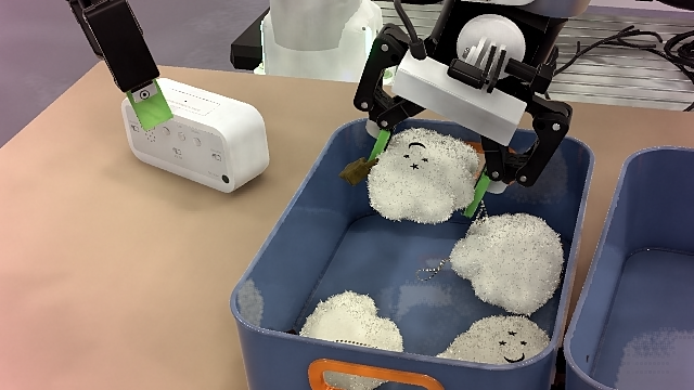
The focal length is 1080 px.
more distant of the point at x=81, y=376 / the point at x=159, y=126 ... The point at x=159, y=126.
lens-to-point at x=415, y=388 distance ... 70.0 cm.
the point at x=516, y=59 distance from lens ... 64.4 cm.
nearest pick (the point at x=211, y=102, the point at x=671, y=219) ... The point at x=671, y=219.
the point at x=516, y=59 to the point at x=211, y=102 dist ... 36.9 cm.
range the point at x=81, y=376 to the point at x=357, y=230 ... 24.7 cm.
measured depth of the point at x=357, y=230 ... 86.8 cm.
